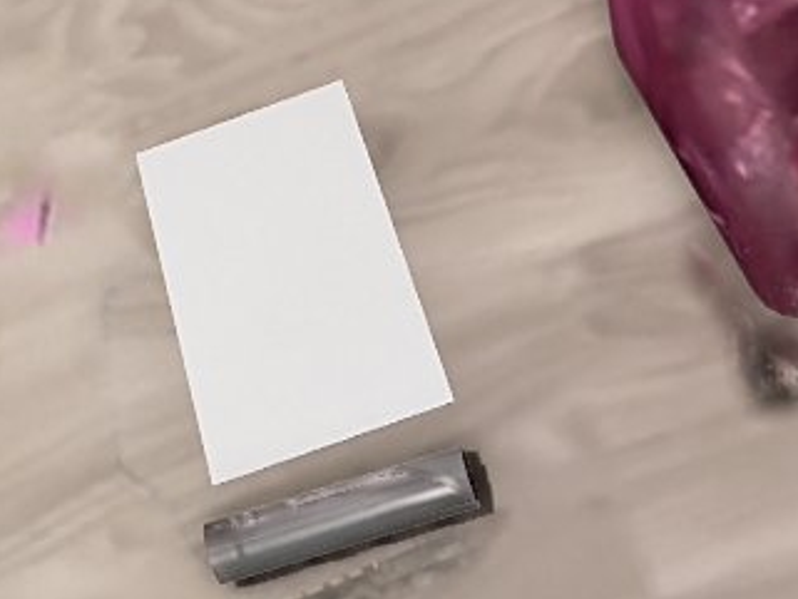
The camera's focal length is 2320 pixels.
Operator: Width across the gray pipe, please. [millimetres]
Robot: 25 millimetres, roughly.
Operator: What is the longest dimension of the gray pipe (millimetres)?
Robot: Estimated 108 millimetres.
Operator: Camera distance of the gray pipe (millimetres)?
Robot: 903 millimetres.
